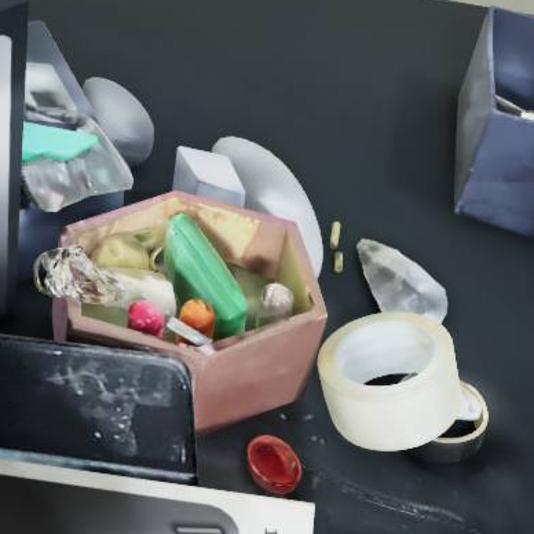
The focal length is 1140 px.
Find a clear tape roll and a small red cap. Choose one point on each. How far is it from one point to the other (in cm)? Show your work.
Clear tape roll: pixel (431, 350), depth ≈ 50.1 cm
Small red cap: pixel (264, 467), depth ≈ 47.5 cm
Gap in the image plane ≈ 8.6 cm
Depth gap = 50.1 - 47.5 = 2.6 cm
Total distance = sqrt(gap in the image plane^2 + depth gap^2) = sqrt(8.6^2 + 2.6^2) = 9.0 cm
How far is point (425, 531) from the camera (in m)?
0.461
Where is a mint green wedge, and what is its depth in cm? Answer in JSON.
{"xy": [66, 139], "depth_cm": 56.2}
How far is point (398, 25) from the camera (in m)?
0.875
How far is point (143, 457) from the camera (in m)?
0.439
